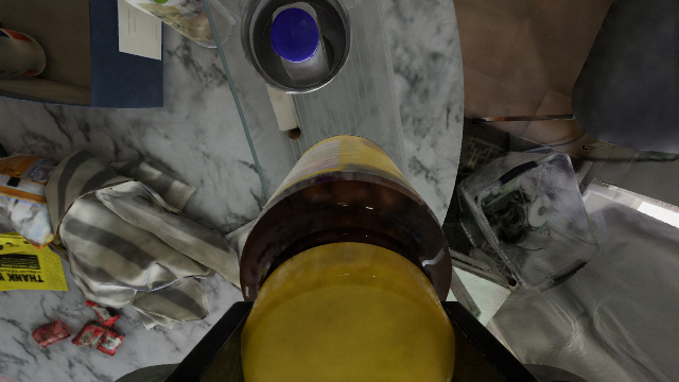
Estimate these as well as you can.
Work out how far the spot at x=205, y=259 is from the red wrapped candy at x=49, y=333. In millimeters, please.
363
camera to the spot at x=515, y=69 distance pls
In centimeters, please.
106.3
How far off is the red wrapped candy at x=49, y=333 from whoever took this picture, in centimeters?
50.3
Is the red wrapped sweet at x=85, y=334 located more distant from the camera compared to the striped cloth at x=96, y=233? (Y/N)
Y
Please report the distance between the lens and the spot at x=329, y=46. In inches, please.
14.4
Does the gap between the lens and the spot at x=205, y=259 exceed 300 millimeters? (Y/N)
Y
